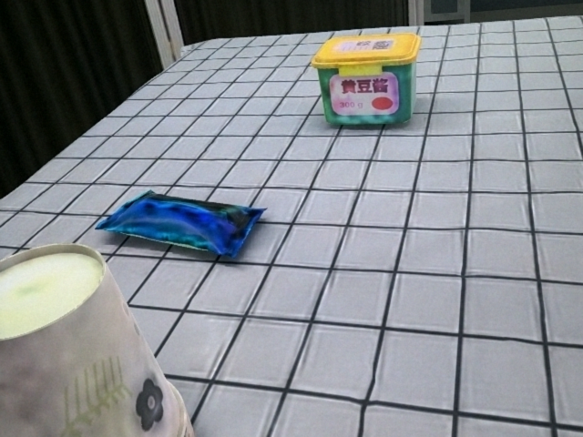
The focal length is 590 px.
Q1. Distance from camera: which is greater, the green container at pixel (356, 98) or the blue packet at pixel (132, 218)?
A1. the green container

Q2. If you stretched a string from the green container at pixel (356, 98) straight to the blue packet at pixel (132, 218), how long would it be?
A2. approx. 22.2 cm

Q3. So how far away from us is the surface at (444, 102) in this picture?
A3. approx. 53.8 cm

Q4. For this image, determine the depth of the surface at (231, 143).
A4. approx. 52.4 cm

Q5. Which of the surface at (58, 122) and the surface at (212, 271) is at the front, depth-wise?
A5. the surface at (212, 271)

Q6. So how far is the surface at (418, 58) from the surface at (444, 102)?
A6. approx. 13.5 cm

